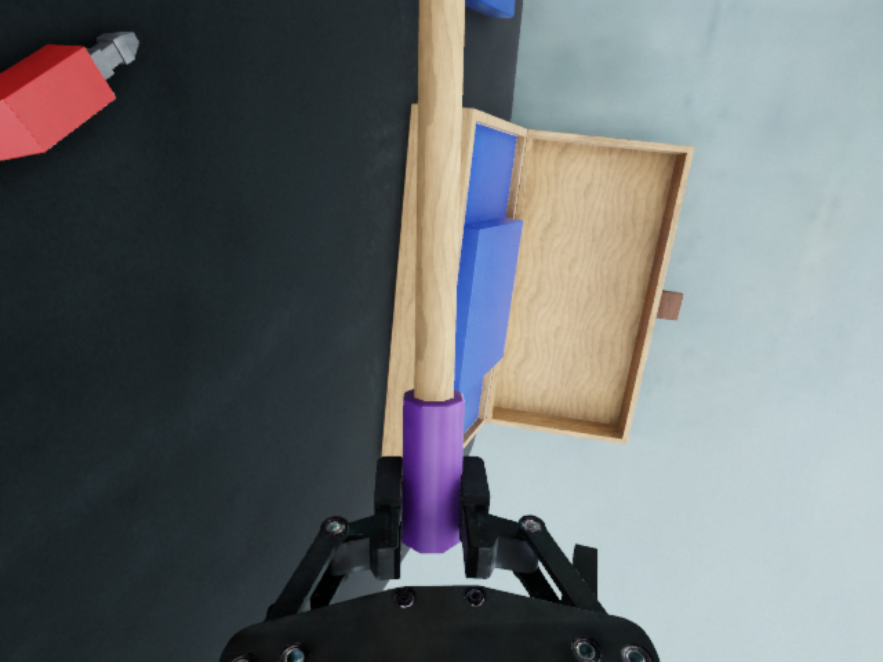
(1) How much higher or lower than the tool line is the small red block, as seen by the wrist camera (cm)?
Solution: 11.4 cm up.
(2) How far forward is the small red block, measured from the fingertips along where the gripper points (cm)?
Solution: 1.5 cm or so.
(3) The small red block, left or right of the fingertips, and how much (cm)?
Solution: Around 9.2 cm to the left.
